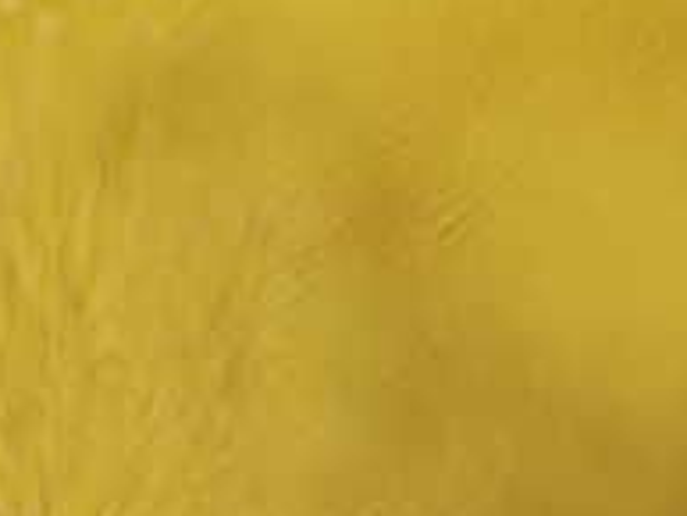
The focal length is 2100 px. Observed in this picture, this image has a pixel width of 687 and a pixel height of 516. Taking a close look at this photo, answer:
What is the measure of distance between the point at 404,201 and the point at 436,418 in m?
0.011

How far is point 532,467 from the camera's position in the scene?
9.2 cm

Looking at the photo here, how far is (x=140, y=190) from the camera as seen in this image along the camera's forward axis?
97mm

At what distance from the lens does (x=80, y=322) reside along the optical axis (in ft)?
0.308

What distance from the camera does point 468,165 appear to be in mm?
99

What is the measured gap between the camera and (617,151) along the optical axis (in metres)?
0.100

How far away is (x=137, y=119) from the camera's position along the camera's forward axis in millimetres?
99

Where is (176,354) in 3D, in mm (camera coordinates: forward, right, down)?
(94, -7, 4)

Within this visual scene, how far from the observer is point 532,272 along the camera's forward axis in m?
0.097

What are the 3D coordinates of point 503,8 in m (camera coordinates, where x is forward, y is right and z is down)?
(0.103, 0.008, -0.012)

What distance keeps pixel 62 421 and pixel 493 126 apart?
2.5 cm

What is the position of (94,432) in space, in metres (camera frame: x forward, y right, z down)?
(0.091, -0.011, 0.008)

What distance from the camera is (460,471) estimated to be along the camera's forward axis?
9.2cm

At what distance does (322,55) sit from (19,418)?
24 millimetres

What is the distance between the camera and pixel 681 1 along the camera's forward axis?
104mm
